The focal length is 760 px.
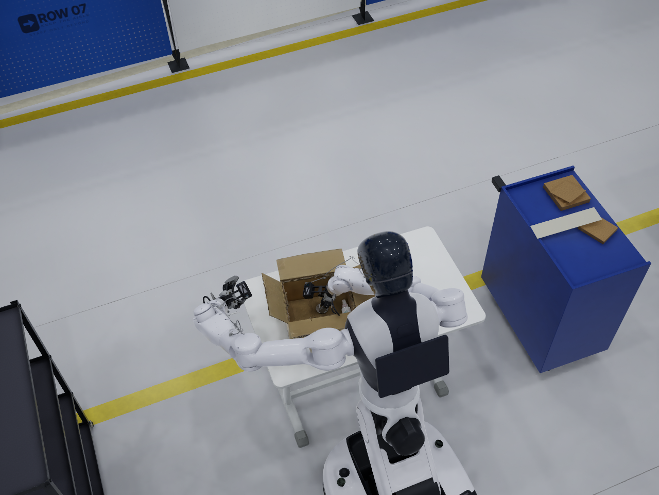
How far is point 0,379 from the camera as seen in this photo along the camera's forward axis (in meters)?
2.844

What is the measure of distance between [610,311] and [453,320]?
127.5cm

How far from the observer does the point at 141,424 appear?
3909 mm

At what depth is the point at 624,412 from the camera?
3894 mm

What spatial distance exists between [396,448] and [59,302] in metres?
2.387

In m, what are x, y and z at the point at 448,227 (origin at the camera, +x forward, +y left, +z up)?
(4.684, -0.730, 0.121)

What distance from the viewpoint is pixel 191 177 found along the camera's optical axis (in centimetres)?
499.6

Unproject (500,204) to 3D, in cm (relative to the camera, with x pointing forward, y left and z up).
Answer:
(381.8, -85.2, 21.5)

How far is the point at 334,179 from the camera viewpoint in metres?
4.960

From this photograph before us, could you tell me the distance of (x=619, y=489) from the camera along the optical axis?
11.964 ft

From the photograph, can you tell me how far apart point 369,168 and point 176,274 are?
1.440 metres

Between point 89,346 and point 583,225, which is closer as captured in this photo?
point 583,225

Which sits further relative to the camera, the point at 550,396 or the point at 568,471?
the point at 550,396

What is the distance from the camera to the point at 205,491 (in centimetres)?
368.3

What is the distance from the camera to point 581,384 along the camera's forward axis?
3.997m

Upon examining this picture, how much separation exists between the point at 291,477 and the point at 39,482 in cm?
141.8

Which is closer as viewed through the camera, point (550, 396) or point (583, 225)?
point (583, 225)
